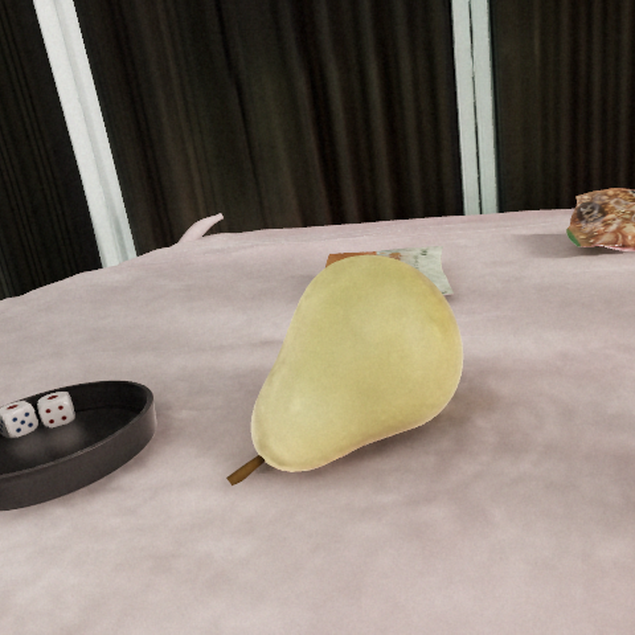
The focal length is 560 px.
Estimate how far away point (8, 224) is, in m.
1.023
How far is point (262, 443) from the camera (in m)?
0.194
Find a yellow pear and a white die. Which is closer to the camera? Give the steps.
Yellow pear: pixel (336, 392), depth ≈ 19.3 cm
White die: pixel (58, 409), depth ≈ 24.9 cm
Comparison: 19.3 < 24.9
Answer: yellow pear
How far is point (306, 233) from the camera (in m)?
0.776
